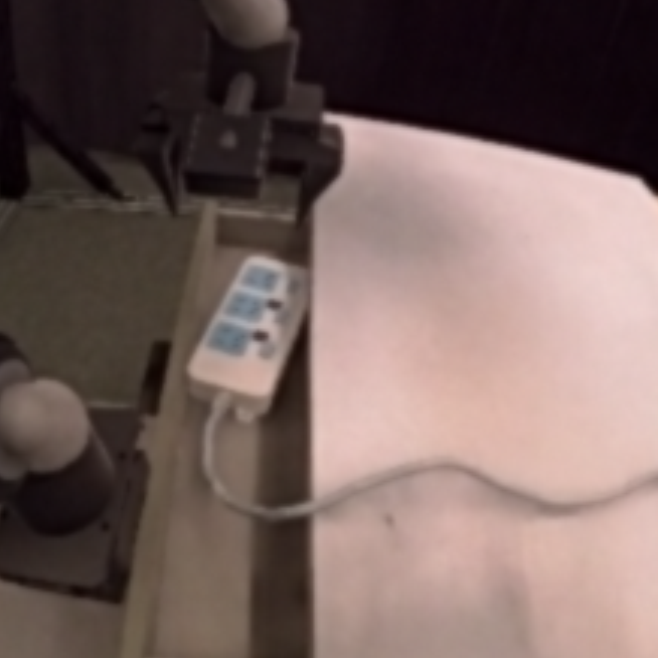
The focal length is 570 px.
### what is distance between the white power strip at (249, 372) and the point at (25, 209)
A. 2.8 m B. 1.4 m
B.

### Is the point at (194, 212) or the white power strip at (249, 372) the nearer one?
A. the point at (194, 212) B. the white power strip at (249, 372)
B.

### From the camera, how far is the point at (327, 67)?
A. 1.5 m B. 2.5 m
A.

